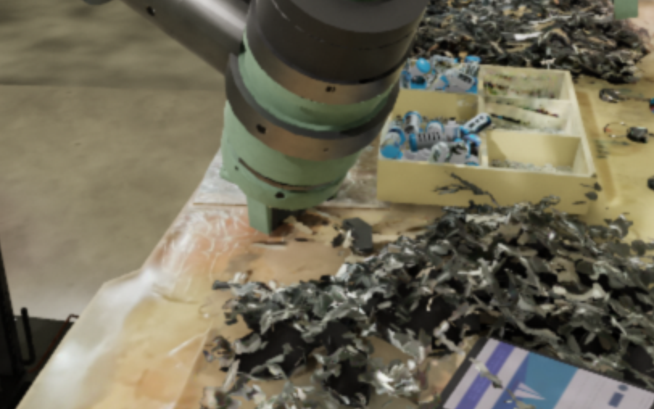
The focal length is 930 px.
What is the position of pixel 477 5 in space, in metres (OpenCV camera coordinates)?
(0.191, -0.254, 1.215)

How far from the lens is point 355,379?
599 mm

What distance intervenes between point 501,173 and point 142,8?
17.66 inches

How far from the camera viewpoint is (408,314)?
2.144ft

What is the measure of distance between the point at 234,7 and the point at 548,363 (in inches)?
12.99

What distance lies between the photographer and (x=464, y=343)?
0.635 metres

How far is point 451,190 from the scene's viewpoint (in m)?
0.791

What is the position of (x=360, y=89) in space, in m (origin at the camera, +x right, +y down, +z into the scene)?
(0.013, -0.046, 0.374)

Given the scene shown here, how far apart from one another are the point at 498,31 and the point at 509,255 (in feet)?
1.664

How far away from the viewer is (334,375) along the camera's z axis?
23.78 inches

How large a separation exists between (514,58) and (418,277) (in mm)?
476

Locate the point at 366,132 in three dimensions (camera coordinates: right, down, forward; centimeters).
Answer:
(1.7, -3.1, 40.3)

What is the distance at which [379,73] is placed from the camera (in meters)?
0.374

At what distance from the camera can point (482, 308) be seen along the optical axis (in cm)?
62.9

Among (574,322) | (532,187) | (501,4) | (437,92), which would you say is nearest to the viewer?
(574,322)

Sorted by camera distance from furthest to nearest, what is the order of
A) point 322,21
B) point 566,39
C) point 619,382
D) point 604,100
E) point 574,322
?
point 566,39 → point 604,100 → point 574,322 → point 619,382 → point 322,21

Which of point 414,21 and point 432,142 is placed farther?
point 432,142

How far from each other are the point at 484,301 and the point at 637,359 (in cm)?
11.0

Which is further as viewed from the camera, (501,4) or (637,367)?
(501,4)

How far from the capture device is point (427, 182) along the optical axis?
0.811 meters

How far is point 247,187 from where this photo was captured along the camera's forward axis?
449mm

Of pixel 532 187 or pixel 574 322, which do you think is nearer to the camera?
pixel 574 322

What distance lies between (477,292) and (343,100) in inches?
12.53
